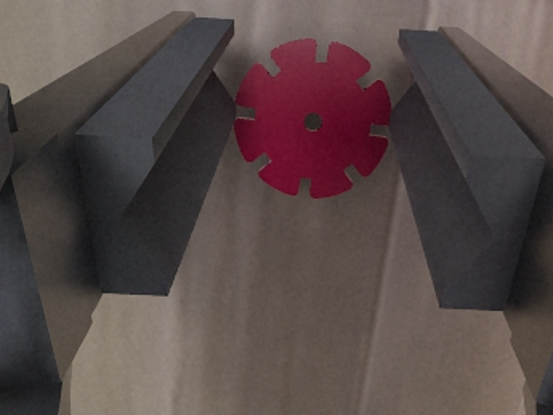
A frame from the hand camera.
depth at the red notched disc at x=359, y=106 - 4.6 inches
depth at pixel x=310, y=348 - 6.7 inches
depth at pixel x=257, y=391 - 6.9 inches
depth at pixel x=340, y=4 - 5.6 inches
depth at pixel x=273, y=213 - 6.3 inches
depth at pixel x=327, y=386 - 6.8 inches
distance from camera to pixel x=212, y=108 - 4.1 inches
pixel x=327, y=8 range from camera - 5.6 inches
